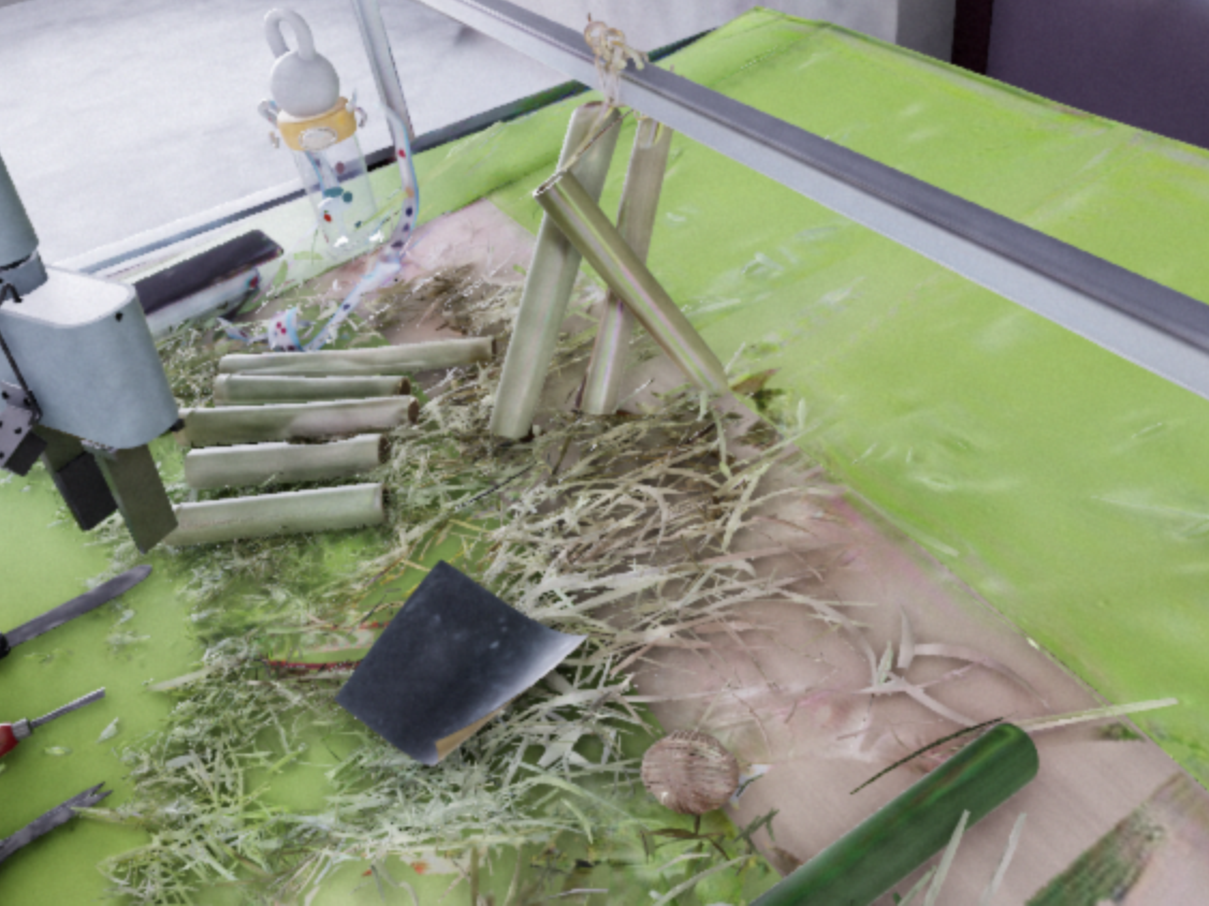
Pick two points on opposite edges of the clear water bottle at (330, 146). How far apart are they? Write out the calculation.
True span ~ 26.3 cm
Edge pixels: (264, 18), (380, 242)
Span in the image = sqrt((380 - 264)**2 + (242 - 18)**2) = 252 px
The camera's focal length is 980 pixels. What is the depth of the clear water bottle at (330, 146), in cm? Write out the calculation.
Distance from the camera = focal length * true span / span in the image = 980 * 26.3 / 252 = 102.3 cm
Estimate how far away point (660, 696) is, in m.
0.61
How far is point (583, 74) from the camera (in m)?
0.78
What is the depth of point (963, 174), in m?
1.10
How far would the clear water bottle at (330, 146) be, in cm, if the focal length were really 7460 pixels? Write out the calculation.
Distance from the camera = focal length * true span / span in the image = 7460 * 26.3 / 252 = 778.6 cm
